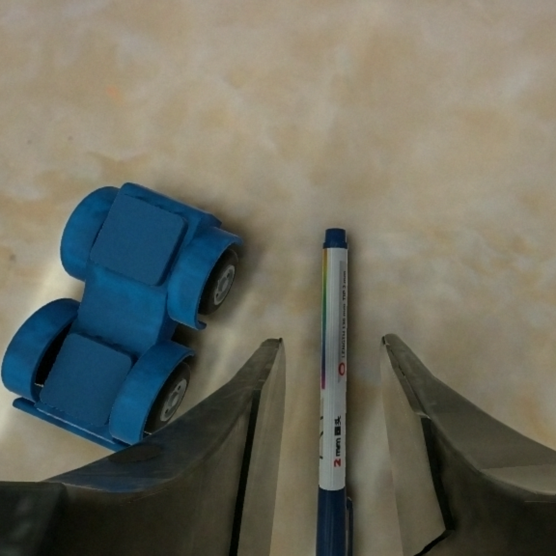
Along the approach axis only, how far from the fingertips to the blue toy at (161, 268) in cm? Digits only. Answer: 2.0
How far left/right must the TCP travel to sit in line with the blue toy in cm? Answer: 5.9 to the left
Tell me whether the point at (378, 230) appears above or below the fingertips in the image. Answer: above
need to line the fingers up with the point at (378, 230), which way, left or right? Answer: right
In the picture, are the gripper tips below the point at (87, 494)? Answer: no
